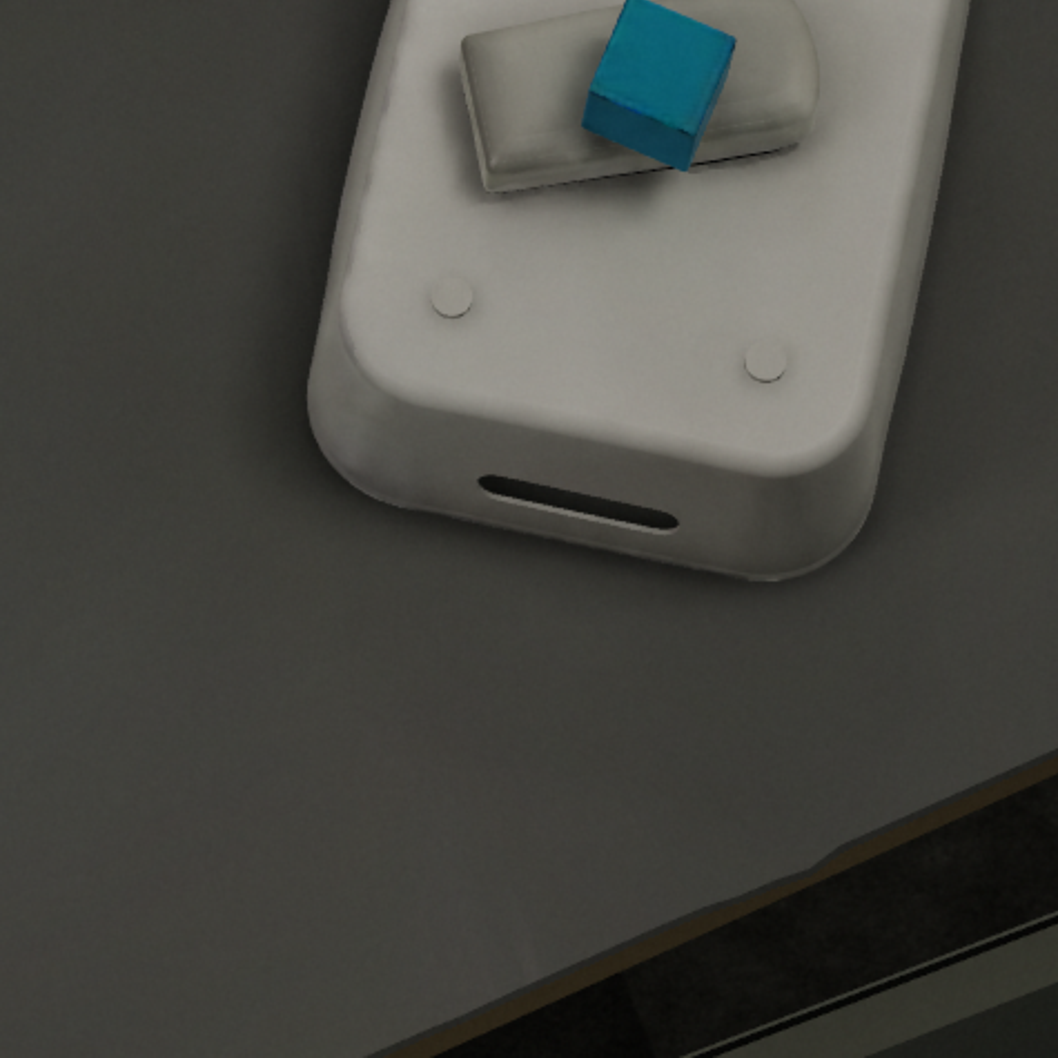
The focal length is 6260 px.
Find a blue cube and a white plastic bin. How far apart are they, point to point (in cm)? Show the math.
Blue cube: at (635, 81), depth ≈ 208.3 cm
White plastic bin: at (742, 368), depth ≈ 211.5 cm
Offset across the image ≈ 10.5 cm
Depth offset = 211.5 - 208.3 = 3.2 cm
Straight-line distance = √(offset across the image² + depth offset²) = √(10.5² + 3.2²) = 11.0 cm
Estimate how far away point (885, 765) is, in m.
2.150
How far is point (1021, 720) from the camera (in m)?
2.155
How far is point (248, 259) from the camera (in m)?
2.238
